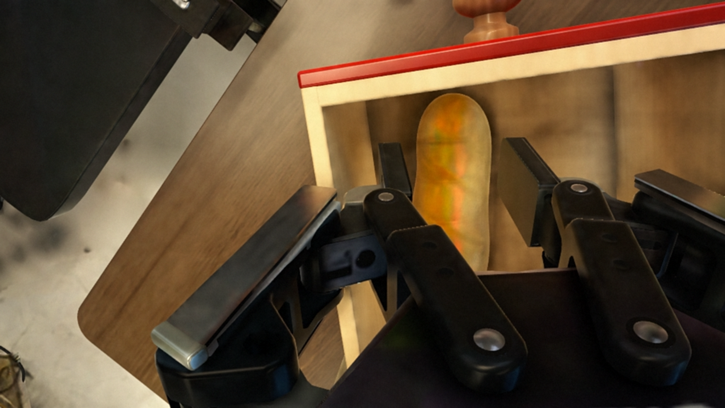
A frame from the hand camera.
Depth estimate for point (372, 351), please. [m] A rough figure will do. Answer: roughly 0.08 meters
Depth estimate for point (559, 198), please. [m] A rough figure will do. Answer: roughly 0.12 meters
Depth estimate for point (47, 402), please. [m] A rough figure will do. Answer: roughly 1.25 meters
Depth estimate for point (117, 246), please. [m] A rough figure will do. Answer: roughly 1.11 meters
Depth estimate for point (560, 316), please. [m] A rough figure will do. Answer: roughly 0.09 meters
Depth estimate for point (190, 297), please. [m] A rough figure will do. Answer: roughly 0.09 meters
